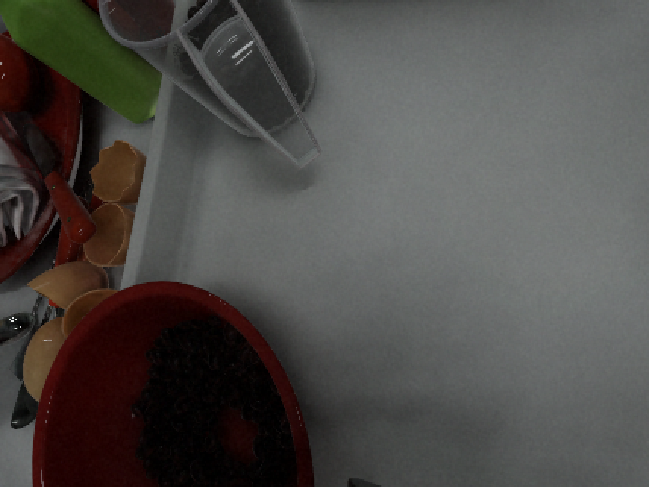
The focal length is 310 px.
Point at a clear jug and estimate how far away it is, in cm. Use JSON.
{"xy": [237, 44], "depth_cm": 11.5}
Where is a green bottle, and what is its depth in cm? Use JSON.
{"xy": [97, 55], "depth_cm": 19.6}
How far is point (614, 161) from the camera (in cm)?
13.7
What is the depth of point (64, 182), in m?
0.228
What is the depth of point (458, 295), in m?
0.153
